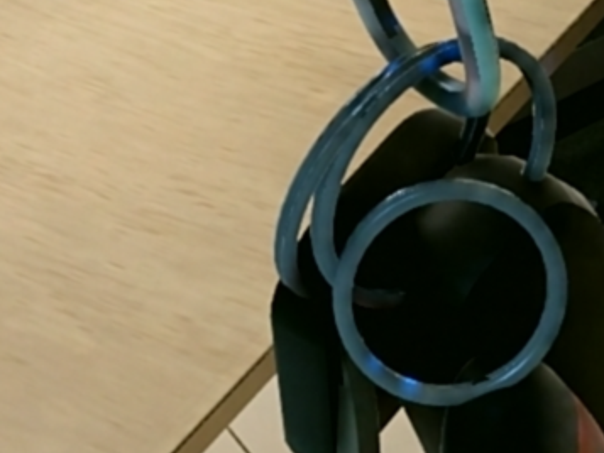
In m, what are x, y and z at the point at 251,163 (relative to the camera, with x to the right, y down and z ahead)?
(-0.014, -0.017, 0.508)

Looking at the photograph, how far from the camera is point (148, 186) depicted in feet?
1.661

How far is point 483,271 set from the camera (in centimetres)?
16.2

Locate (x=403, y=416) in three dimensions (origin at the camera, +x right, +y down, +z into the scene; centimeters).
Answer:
(7.9, 14.9, 147.6)

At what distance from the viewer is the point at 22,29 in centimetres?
57.3

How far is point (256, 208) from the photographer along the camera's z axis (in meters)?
0.493

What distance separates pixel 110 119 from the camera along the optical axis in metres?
0.532

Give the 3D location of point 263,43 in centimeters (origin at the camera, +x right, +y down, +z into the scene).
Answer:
(-1.1, -5.3, 55.0)

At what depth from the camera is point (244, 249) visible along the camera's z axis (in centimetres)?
48.1

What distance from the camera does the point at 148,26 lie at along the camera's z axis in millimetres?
565

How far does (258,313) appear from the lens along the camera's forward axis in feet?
1.516

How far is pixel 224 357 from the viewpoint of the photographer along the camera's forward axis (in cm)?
45.2
